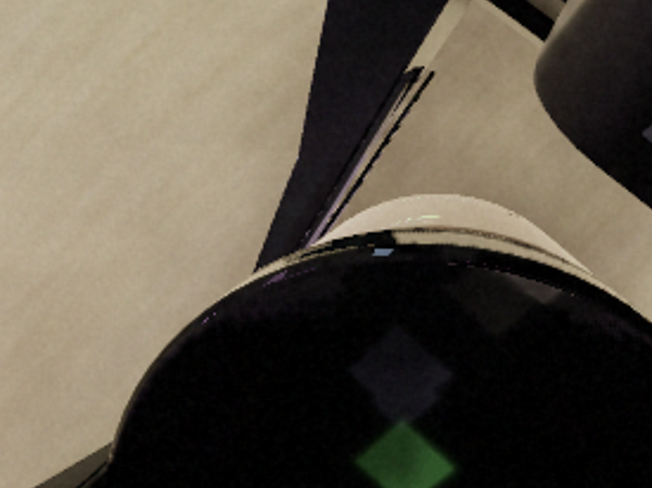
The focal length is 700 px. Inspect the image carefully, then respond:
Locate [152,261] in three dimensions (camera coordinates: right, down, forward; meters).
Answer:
(-0.053, 0.006, 0.213)

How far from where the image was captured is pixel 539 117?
213mm

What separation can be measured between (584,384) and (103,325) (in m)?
0.17

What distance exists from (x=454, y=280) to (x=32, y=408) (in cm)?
18.8

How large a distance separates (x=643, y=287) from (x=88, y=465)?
0.19 metres

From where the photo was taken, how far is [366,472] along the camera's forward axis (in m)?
0.08

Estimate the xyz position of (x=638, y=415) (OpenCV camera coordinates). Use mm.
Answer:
(35, 20, 73)

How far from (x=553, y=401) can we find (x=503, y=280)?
0.01 meters

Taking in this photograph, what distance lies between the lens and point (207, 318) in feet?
0.26

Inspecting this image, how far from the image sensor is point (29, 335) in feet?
0.70

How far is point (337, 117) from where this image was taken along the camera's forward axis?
115 millimetres

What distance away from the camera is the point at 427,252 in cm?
7.4

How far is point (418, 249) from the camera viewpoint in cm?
7.4

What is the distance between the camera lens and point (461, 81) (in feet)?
0.69

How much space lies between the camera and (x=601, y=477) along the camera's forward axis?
0.07 meters

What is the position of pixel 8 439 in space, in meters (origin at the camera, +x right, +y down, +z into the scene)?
(-0.108, 0.068, 0.217)
